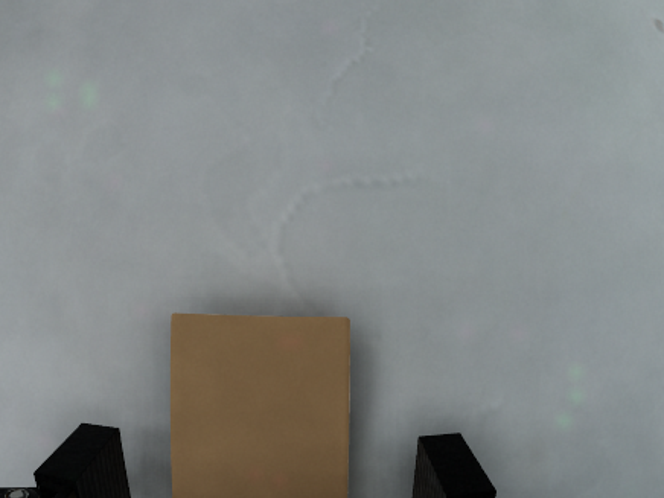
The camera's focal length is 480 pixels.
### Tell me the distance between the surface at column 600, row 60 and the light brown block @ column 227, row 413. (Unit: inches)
Looks like 5.1 inches.

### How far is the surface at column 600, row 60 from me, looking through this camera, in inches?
Roughly 4.5 inches.

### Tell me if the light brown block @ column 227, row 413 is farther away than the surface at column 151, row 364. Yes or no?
no

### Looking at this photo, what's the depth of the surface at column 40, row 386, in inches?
Somewhere near 3.7 inches.

